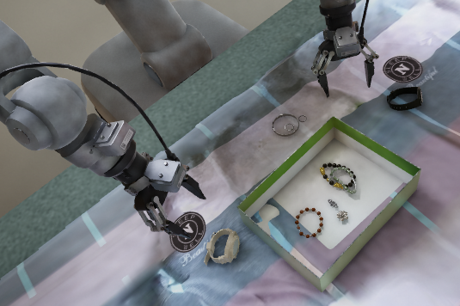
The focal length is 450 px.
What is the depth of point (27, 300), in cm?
87.6
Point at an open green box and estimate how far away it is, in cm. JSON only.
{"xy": [340, 143], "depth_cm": 93.9}
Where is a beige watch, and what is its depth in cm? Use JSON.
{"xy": [232, 248], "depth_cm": 81.5}
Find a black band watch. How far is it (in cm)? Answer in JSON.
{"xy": [399, 108], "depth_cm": 94.9}
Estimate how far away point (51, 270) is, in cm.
90.5
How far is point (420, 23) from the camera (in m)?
1.092
